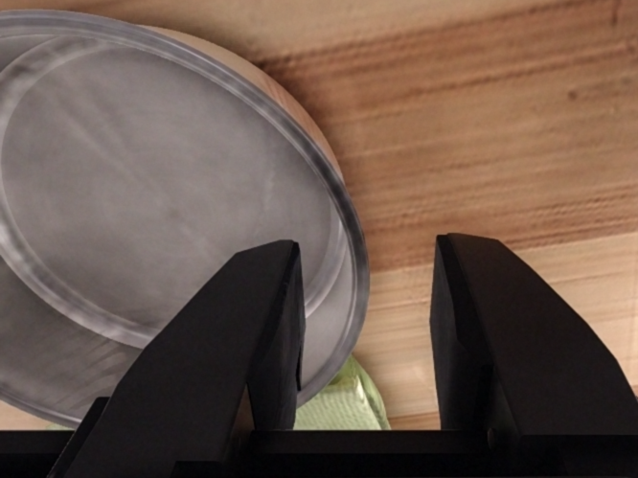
**Question:** State the lateral offset of the spot at pixel (87, 379) with respect to the gripper tips.
**Answer:** left by 7.2 centimeters

**Question:** Say whether the arm needs to shift left or right to align with the spot at pixel (165, 68).
**Answer:** left

**Question:** which way to nudge the arm for the spot at pixel (153, 300), left or right
**Answer:** left

**Question:** would 5 centimeters of forward travel leave the gripper short of the spot at pixel (153, 300)
True or false?
**Answer:** false

**Question:** Depth to the spot at pixel (87, 379), please.
**Answer:** about 11.7 centimeters

**Question:** How far up or down in the gripper frame must the TCP shift to be aligned with the spot at pixel (153, 300)?
**Answer:** down by 2.7 centimeters

